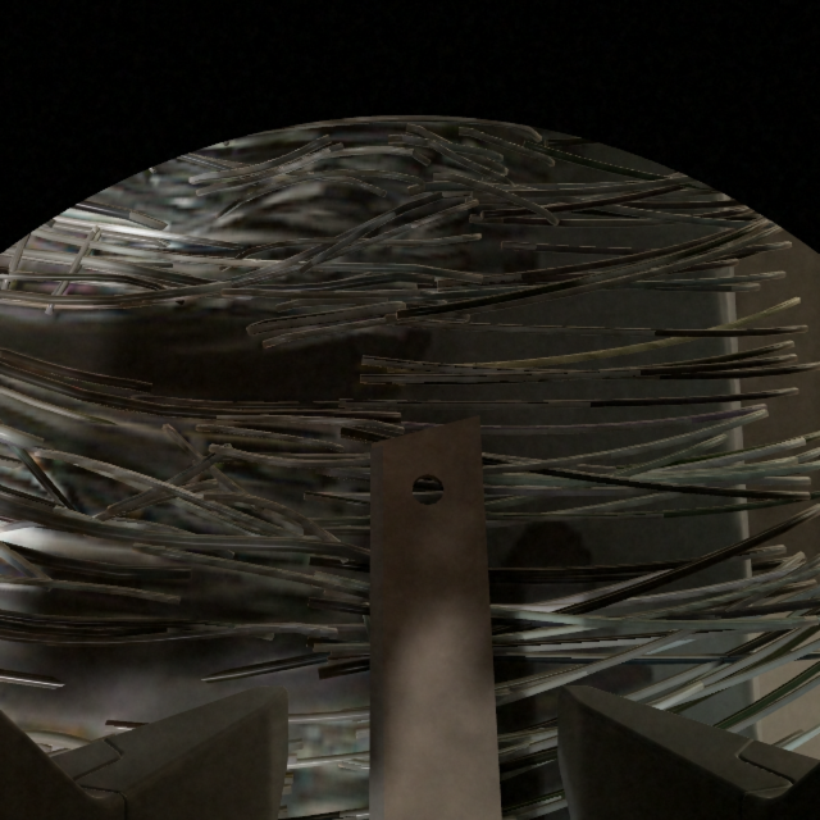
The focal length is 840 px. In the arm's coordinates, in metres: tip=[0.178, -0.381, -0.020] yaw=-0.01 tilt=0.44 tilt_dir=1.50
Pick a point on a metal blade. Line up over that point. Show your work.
Metal blade: at (440, 646)
Going straight down, the gripper lands at: (420, 732)
Error right in the picture ≈ 0.003 m
Error up in the picture ≈ 0.012 m
Picture right, in the arm's axes = (cos(yaw), sin(yaw)) = (cos(-0.01), sin(-0.01)) = (1.000, -0.010)
Picture up, in the arm's axes = (-sin(yaw), cos(yaw)) = (0.010, 1.000)
Move = error right · picture right + error up · picture up = 0.003 · (1.000, -0.010) + 0.012 · (0.010, 1.000) = (0.003, 0.012) m
Goal = tip + move = (0.178, -0.381) + (0.003, 0.012) = (0.181, -0.369) m
Length of the move = √(0.003² + 0.012²) = 0.012 m
Lined up before the move (within 0.02 m)? 0.012 < 0.02, so yes
